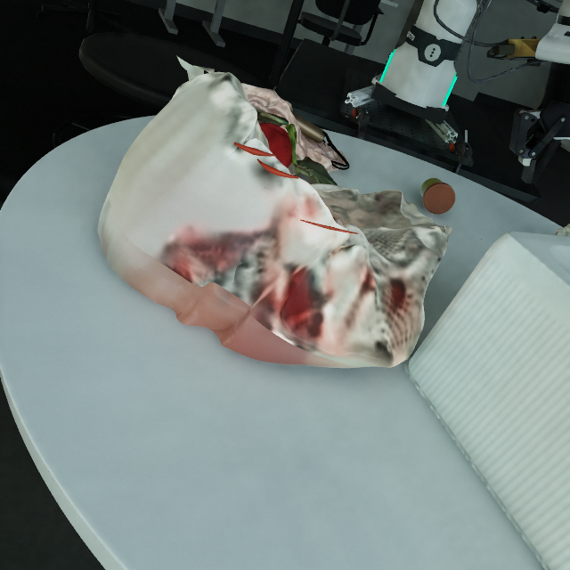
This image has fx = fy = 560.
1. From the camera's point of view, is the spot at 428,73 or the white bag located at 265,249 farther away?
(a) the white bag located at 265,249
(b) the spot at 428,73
(b)
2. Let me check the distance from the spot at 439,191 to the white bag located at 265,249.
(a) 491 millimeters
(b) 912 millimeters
(a)
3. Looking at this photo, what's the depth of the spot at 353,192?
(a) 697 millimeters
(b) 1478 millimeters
(a)
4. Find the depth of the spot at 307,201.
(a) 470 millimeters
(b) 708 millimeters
(a)
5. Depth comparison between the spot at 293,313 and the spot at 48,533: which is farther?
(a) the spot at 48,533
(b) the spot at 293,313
(a)
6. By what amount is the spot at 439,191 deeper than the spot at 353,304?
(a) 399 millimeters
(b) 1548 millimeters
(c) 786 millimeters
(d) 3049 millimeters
(a)
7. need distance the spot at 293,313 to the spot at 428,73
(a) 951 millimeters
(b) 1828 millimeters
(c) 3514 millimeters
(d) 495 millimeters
(a)
